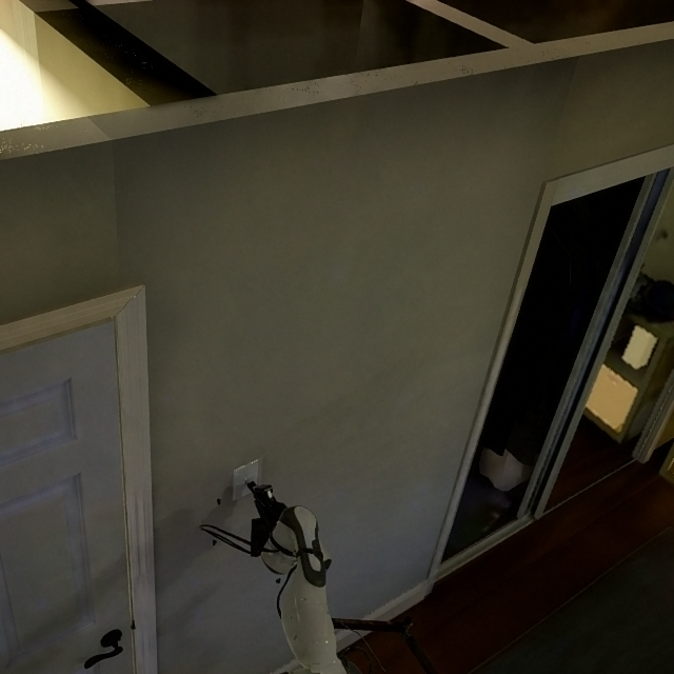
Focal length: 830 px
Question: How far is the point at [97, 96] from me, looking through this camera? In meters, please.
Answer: Depth: 1.86m.

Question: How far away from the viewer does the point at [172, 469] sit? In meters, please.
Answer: Close to 2.15m.

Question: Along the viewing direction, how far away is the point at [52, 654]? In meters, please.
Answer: 2.27m.

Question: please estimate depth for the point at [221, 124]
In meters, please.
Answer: It's roughly 1.65m from the lens.

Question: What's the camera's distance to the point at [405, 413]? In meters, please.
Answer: Looks like 2.73m.

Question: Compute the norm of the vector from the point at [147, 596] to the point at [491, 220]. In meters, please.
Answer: That's roughly 1.47m.

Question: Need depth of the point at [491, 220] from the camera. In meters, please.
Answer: The camera is 2.42m from the point at [491, 220].

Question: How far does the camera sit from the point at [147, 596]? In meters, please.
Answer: Close to 2.38m.

